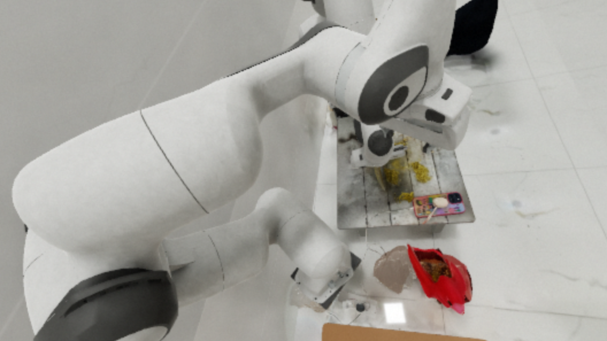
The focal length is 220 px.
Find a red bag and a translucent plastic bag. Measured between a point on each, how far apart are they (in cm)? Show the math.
Red bag: pixel (428, 264), depth ~ 86.0 cm
Translucent plastic bag: pixel (389, 271), depth ~ 86.1 cm
Offset in the image plane ~ 15.3 cm
Depth offset = 86.1 - 86.0 = 0.1 cm
Total distance = sqrt(offset in the image plane**2 + depth offset**2) = sqrt(15.3**2 + 0.1**2) = 15.3 cm
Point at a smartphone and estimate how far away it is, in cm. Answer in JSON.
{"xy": [421, 203], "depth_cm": 79.7}
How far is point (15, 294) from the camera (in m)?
0.271
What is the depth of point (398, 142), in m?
0.949
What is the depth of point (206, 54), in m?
0.558
